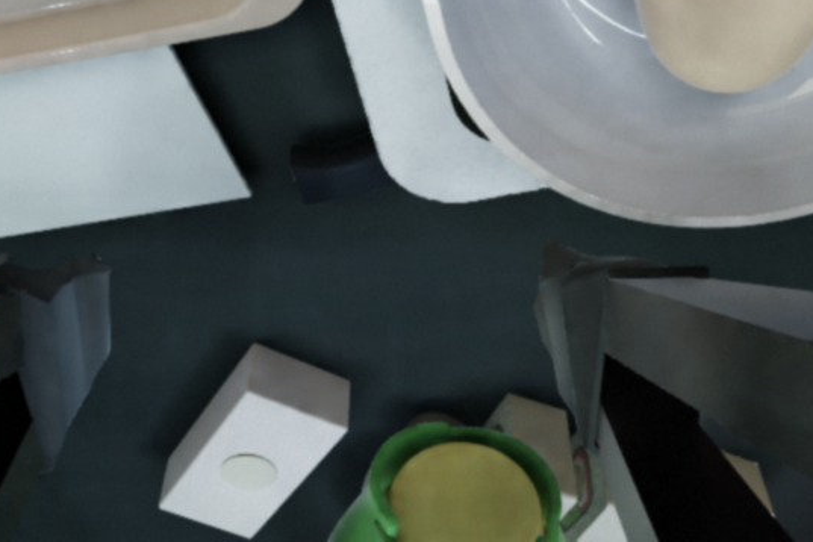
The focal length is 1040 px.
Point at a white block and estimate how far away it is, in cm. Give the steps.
Location: (232, 454)
Opposite edges: (206, 408), (302, 480)
Span in the image = √((302 - 206)² + (480 - 408)²) = 120 px
Actual span ≈ 4.0 cm
Depth = focal length × actual span / span in the image = 1040 × 4.0 / 120 = 34.7 cm
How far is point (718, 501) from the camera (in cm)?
11.2
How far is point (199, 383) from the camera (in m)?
0.350
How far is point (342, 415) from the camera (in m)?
0.332
